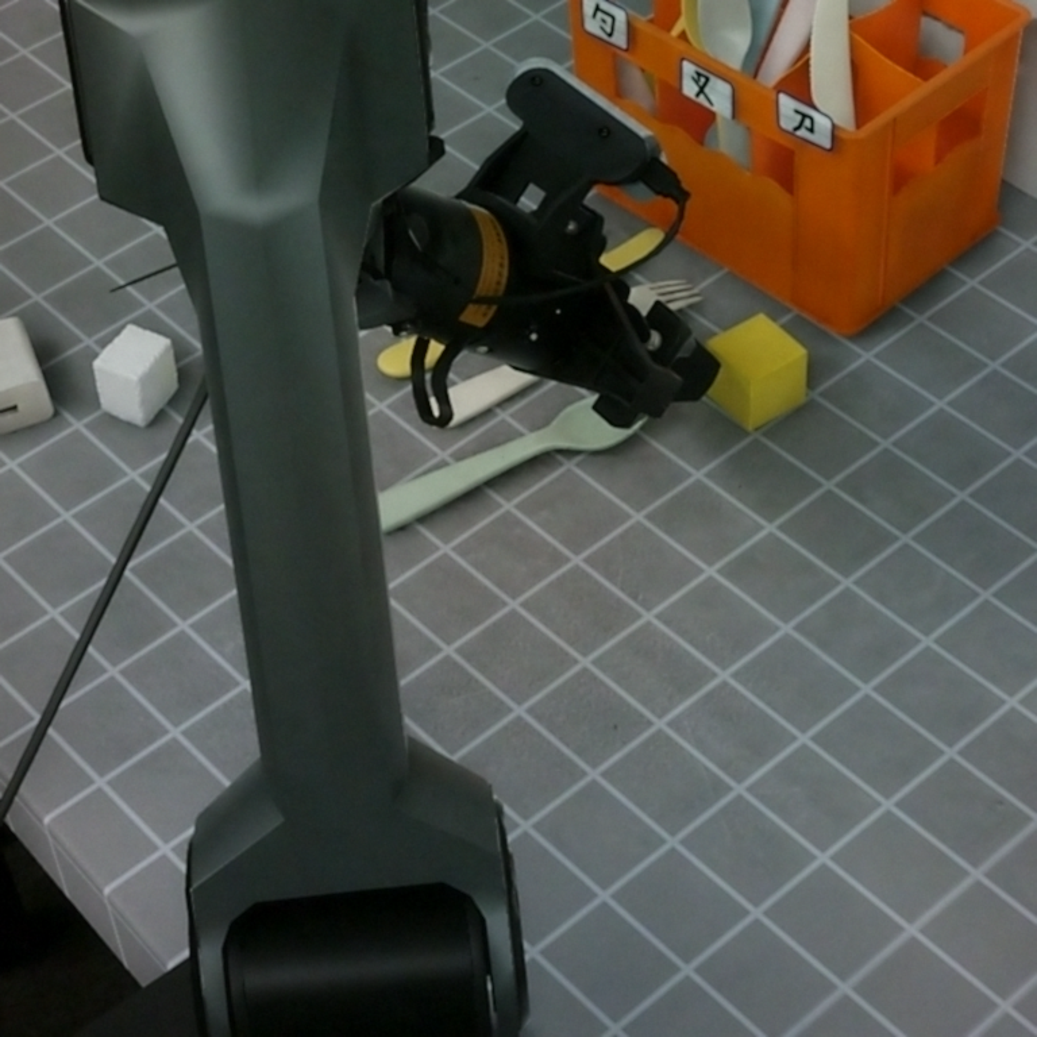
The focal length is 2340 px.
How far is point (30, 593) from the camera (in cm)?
107.8
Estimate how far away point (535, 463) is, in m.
1.116
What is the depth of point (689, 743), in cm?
99.7
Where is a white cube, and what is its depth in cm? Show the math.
Pixel: (134, 390)
Edges: (105, 410), (168, 339)
Size in the image = sqrt((168 - 105)**2 + (410 - 339)**2) = 95 px
Actual size ~ 4.8 cm
Distance = focal length * actual size / size in the image = 2340 * 4.8 / 95 = 118.2 cm
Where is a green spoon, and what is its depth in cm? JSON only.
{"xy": [589, 427], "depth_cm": 112.5}
